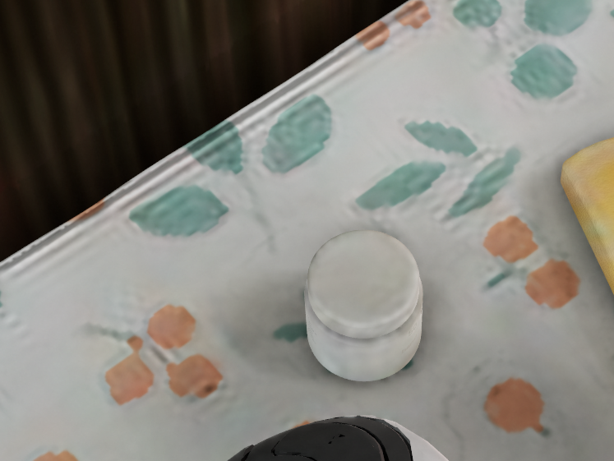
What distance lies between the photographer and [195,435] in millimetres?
754

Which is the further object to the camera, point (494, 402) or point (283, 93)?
point (283, 93)

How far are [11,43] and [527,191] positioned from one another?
10.10 inches

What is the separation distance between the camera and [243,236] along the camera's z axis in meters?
0.80

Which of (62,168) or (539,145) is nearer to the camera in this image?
(539,145)

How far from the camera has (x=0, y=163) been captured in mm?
918

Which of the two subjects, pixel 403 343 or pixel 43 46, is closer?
pixel 403 343

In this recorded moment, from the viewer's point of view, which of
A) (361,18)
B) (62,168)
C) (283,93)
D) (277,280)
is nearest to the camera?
(277,280)

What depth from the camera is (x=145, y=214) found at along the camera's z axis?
2.663 ft

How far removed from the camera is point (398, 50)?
33.64 inches

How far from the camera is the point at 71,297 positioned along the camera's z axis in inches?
31.14

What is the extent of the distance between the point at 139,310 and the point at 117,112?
0.20 metres

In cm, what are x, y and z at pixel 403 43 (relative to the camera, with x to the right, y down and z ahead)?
(4.6, -9.0, 85.6)

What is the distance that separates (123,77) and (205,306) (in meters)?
0.19

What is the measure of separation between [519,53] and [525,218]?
0.09 m

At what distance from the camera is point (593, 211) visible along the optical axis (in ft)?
2.53

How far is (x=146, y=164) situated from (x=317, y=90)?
0.20 meters

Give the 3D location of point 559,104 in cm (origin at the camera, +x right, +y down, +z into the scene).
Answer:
(11.9, -5.9, 83.5)

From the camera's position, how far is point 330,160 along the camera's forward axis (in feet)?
2.70

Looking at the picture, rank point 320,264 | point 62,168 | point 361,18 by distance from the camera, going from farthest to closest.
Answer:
point 361,18 → point 62,168 → point 320,264

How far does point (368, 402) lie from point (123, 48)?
26.1cm

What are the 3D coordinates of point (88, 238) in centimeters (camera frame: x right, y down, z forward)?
(-10.0, 0.4, 80.6)

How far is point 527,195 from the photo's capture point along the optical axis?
810mm
